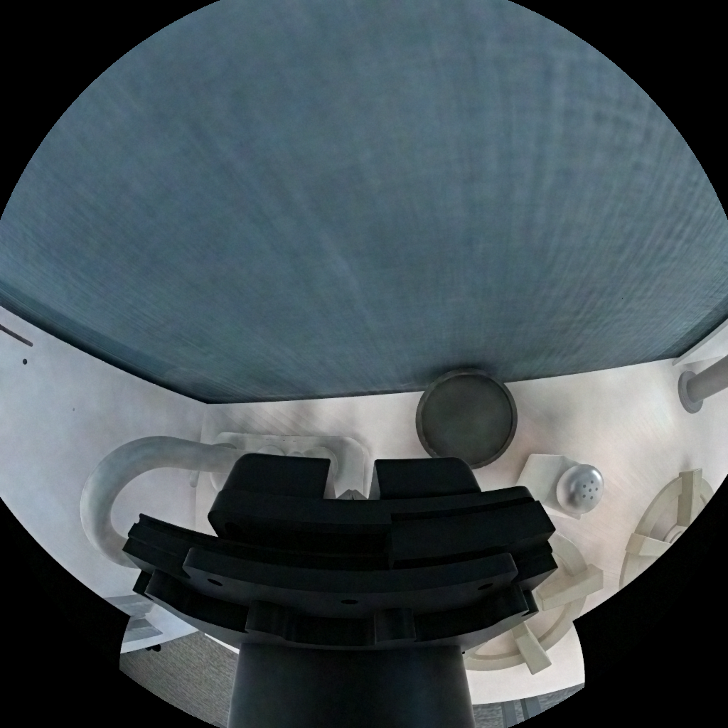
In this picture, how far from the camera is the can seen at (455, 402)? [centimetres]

15.9

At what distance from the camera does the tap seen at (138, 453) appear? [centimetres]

9.4

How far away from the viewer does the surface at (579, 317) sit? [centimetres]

10.1

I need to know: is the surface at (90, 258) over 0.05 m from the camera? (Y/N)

Y

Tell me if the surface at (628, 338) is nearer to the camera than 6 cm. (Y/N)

N

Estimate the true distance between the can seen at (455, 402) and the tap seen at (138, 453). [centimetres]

17.9

